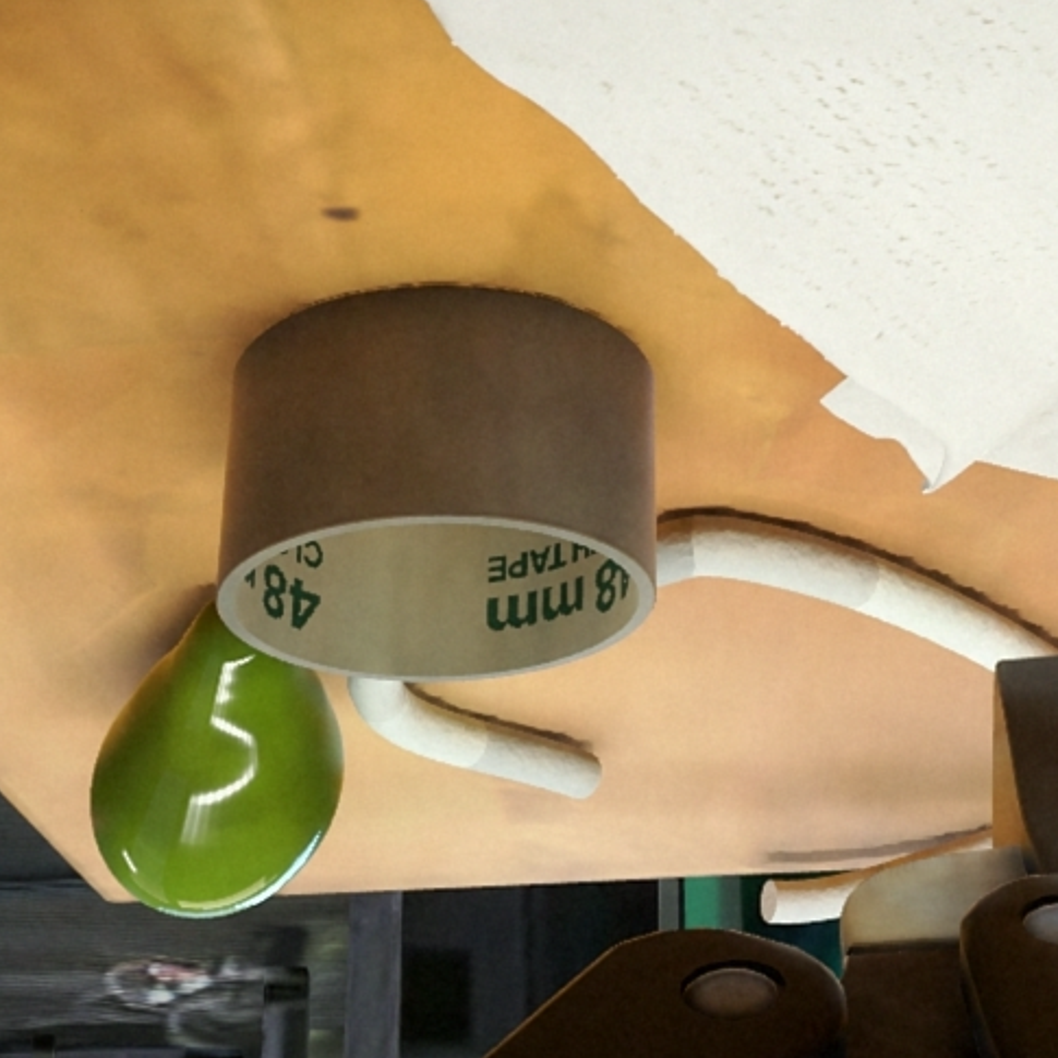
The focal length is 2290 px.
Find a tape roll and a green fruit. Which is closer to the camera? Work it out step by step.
Tape roll: pixel (461, 461), depth ≈ 41.9 cm
Green fruit: pixel (269, 753), depth ≈ 56.5 cm
Compare the depths: 41.9 < 56.5
Closer: tape roll
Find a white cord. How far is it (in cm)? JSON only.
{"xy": [827, 576], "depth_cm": 54.5}
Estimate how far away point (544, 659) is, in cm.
48.4
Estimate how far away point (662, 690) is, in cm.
64.6
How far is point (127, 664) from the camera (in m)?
0.604
